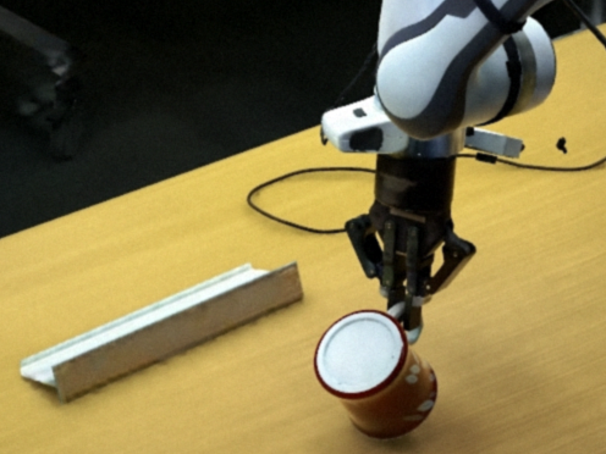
Operator: i need the depth for the angled bar at column 191, row 324
Tell me briefly.
Robot: The angled bar at column 191, row 324 sits about 356 cm away.
Operator: Looking at this photo, is the point at column 263, row 316 farther from the camera than the point at column 42, row 197? True or false?
Robot: false
Operator: Depth-wise, how much farther is the point at column 11, row 197 than the point at column 103, row 396? Tell me briefly.
Robot: Roughly 183 cm.
Operator: How far is the red mug at column 359, row 370 from where the picture was taken? Tell me briefly.
Robot: Around 335 cm.
Operator: The point at column 430, row 391 is how far from the camera? Tell me briefly.
Robot: Estimated at 340 cm.
Operator: How far is the point at column 530, row 360 from where the picture was taken? Tell me briefly.
Robot: Close to 353 cm.
